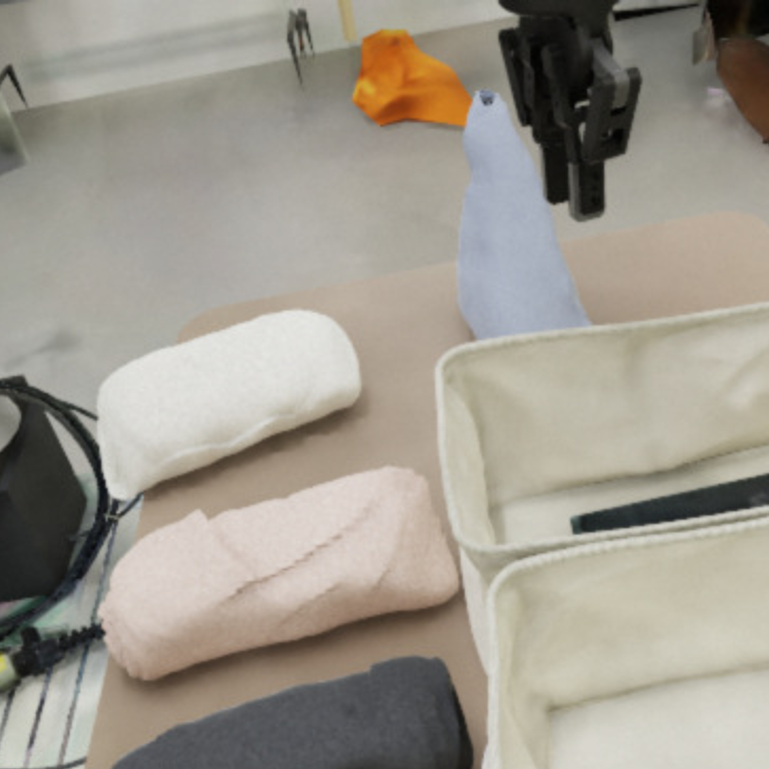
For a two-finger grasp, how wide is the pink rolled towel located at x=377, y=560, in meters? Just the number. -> 0.096
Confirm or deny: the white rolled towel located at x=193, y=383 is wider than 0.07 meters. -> yes
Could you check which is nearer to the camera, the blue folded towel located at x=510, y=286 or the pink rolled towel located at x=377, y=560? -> pink rolled towel
